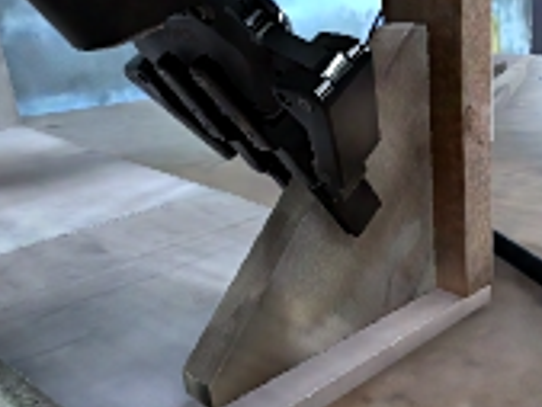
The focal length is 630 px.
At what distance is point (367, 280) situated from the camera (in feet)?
0.99

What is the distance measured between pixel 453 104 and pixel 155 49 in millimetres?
135

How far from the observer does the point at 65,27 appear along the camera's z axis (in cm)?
21.0

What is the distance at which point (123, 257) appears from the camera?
1.429 ft

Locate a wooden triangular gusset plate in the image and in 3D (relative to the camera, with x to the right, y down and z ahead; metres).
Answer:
(309, 257), at (0.019, 0.024, 0.278)

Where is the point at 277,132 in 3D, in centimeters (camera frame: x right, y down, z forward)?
(0.5, -2.6, 24.2)

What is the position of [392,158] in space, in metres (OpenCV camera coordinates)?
(0.060, -0.021, 0.297)

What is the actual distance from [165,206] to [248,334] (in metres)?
0.28

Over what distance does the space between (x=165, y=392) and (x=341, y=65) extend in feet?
0.54

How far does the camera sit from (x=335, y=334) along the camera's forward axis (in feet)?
0.97

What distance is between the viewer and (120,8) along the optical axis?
196mm

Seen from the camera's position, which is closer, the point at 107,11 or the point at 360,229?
the point at 107,11

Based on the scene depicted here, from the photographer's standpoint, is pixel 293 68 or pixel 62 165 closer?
pixel 293 68

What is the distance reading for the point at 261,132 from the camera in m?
0.24

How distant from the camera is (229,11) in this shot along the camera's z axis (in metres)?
0.20

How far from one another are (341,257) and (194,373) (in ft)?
0.26

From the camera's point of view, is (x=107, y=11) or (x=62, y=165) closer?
(x=107, y=11)

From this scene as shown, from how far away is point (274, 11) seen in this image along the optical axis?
20.7cm
